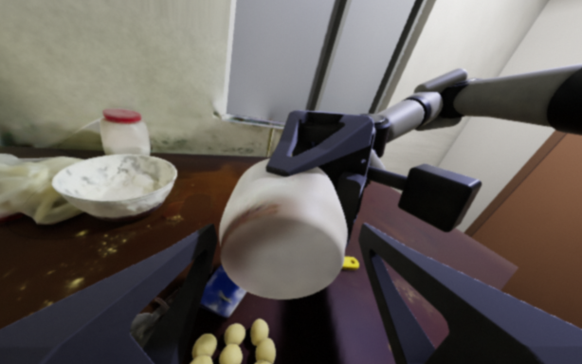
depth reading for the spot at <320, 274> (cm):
9.7
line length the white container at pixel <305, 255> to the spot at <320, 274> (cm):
1.7
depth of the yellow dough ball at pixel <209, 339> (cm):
26.6
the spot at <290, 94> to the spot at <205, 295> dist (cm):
97.1
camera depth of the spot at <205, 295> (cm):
32.7
